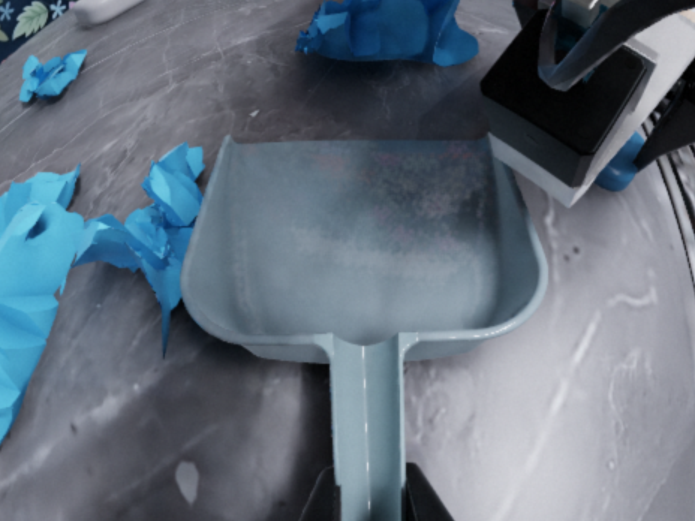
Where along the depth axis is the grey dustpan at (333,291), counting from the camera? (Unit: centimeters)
13.8 centimeters.
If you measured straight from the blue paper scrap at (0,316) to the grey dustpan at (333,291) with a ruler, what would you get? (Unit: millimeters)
143 millimeters.
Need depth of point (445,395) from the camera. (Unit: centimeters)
11.8 centimeters.
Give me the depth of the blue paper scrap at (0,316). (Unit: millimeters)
116 millimeters.
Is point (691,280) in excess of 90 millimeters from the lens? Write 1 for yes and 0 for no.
1
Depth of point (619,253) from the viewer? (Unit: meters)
0.144 meters.
